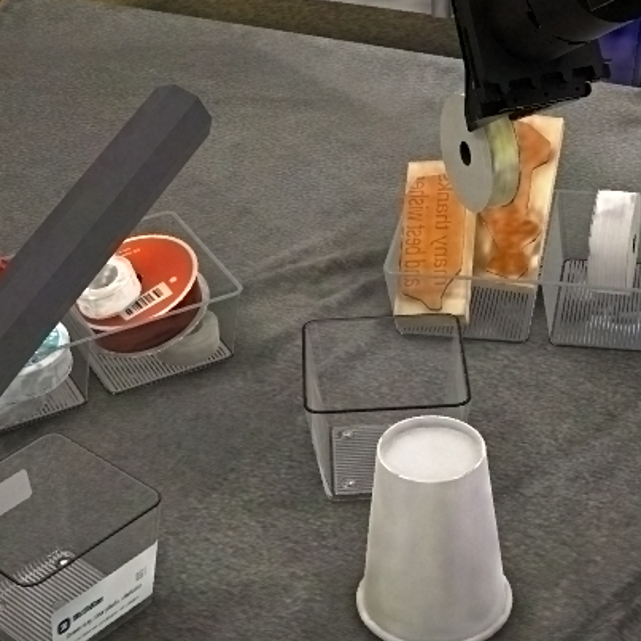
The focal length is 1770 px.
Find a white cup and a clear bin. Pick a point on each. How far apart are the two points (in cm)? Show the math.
White cup: at (436, 514), depth ~ 95.7 cm
Clear bin: at (118, 562), depth ~ 99.2 cm
Difference in the image plane ~ 18.0 cm
Depth difference = 99.2 - 95.7 = 3.5 cm
Total distance = sqrt(difference in the image plane**2 + depth difference**2) = sqrt(18.0**2 + 3.5**2) = 18.3 cm
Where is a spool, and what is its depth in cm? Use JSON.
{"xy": [487, 185], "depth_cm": 108.8}
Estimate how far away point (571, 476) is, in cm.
112.9
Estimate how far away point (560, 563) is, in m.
1.059
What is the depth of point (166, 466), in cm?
115.3
